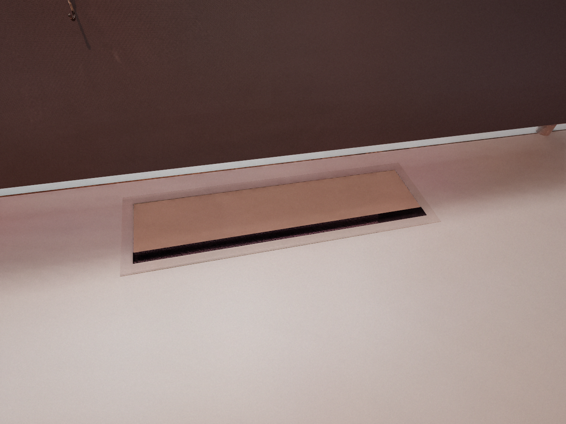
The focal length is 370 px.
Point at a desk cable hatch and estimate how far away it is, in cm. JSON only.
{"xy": [292, 211], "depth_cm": 47.9}
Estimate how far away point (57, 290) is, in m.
0.380
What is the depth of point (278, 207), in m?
0.482
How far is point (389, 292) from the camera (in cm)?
40.6
